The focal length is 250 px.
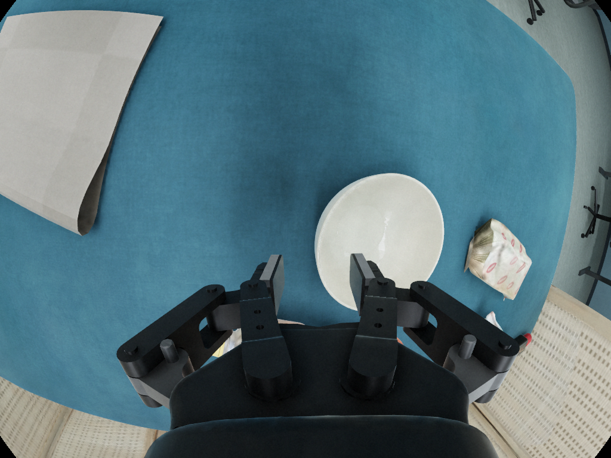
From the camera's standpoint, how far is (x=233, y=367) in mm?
64

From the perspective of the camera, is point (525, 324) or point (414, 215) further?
point (525, 324)

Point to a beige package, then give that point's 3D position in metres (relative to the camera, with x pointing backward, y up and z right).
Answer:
(505, 266), at (-0.270, -0.051, 0.272)

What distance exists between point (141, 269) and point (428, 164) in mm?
318

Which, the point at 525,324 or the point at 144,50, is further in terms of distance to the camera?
the point at 525,324

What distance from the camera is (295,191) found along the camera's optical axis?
8.94 inches

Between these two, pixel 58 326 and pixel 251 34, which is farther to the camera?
pixel 58 326

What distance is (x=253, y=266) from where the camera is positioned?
23.7 cm

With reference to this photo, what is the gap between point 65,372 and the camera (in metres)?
0.22

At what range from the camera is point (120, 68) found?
15.6 cm

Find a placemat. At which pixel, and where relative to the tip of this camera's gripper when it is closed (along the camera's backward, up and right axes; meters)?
(58,92), offset (0.011, 0.164, -0.256)

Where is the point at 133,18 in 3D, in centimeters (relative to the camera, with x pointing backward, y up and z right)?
(-14.0, 19.8, -16.2)

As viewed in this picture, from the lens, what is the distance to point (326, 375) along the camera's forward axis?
0.201ft

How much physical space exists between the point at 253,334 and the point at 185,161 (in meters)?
0.18

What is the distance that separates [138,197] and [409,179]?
233 millimetres

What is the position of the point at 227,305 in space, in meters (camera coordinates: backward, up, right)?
(-0.105, -0.033, -0.034)

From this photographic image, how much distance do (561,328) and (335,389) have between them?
0.73m

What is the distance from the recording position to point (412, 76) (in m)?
0.22

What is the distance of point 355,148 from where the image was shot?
227mm
